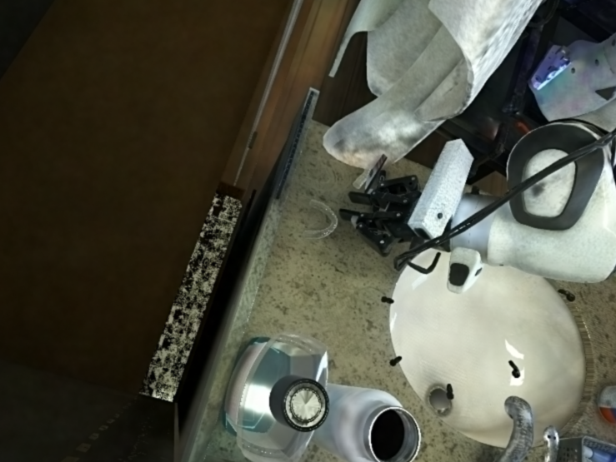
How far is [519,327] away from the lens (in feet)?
2.83

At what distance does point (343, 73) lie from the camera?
6.344ft

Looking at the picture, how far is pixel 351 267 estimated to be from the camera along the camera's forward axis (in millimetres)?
671

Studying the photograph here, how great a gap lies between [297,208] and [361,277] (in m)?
0.15

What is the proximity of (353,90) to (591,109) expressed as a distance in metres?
1.24

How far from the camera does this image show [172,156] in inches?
60.09

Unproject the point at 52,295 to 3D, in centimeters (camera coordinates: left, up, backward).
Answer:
(79.5, -20.0, -128.1)

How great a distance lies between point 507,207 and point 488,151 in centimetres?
37.7

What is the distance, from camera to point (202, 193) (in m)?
1.52

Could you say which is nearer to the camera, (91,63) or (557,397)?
(557,397)

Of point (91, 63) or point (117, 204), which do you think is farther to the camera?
point (91, 63)

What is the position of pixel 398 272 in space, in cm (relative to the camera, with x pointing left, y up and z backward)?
(-15.3, -7.1, -69.4)

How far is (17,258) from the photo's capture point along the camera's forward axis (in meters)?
1.28

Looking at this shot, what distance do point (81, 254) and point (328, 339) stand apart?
1053 millimetres

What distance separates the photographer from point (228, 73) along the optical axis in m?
1.70

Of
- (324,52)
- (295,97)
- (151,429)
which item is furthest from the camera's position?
(324,52)

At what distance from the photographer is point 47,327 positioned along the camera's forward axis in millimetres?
1252
